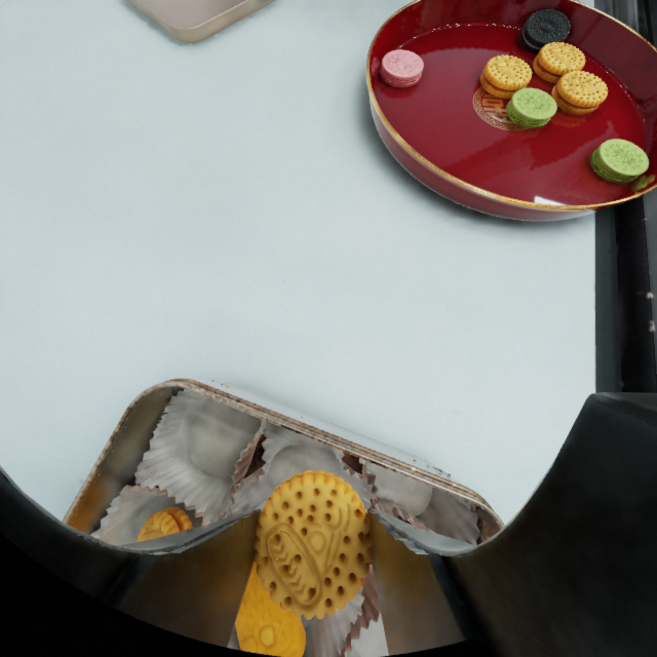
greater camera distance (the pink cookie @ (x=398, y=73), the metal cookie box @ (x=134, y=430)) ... pink cookie
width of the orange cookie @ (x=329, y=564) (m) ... 0.046
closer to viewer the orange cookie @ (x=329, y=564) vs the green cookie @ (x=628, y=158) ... orange cookie
